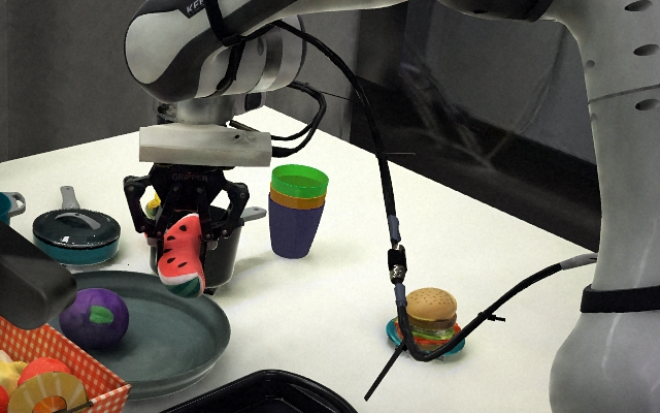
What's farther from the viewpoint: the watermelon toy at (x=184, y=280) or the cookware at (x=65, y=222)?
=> the cookware
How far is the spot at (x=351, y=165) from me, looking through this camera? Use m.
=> 2.02m
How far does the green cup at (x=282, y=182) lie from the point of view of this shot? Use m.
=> 1.62m
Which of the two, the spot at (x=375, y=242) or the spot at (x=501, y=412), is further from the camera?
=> the spot at (x=375, y=242)
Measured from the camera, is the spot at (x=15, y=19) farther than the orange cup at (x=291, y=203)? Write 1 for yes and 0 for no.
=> 1
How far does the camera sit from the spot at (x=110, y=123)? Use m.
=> 2.60m
